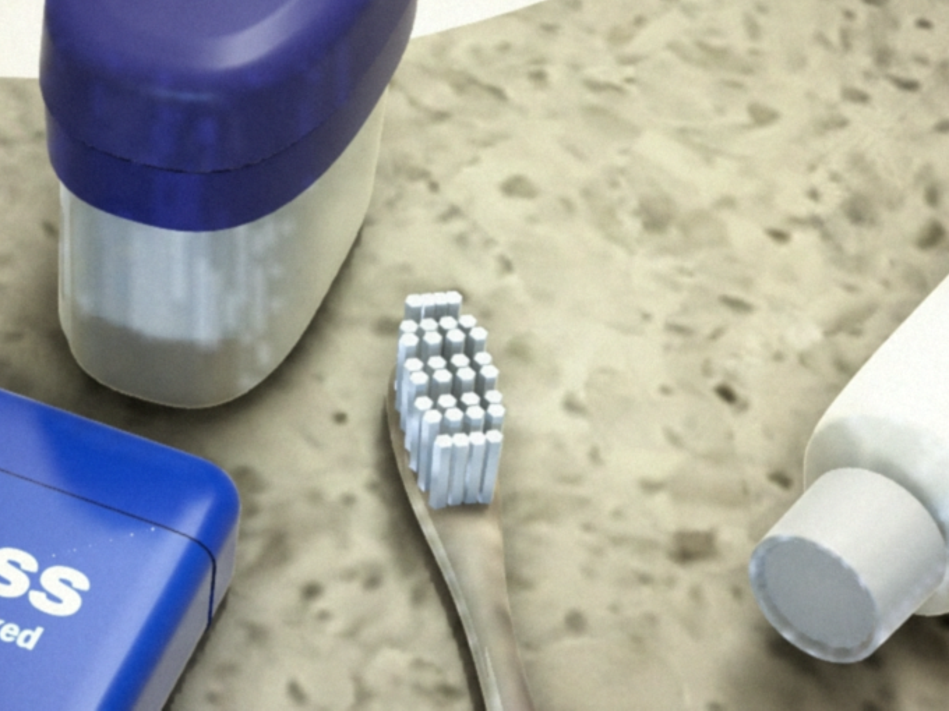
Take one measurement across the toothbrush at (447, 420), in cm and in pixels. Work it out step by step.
True span: about 4.2 cm
Edge pixels: (434, 293), (471, 649)
Span in pixels = sqrt((471 - 434)^2 + (649 - 293)^2) = 358 px
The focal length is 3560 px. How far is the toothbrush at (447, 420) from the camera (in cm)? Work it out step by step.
Distance from the camera = focal length * true span / span in pixels = 3560 * 4.2 / 358 = 41.8 cm
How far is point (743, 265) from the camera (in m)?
0.433
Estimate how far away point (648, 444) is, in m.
0.412
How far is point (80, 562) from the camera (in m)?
0.370
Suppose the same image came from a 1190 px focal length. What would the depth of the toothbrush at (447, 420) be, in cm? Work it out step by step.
Distance from the camera = focal length * true span / span in pixels = 1190 * 4.2 / 358 = 14.0 cm
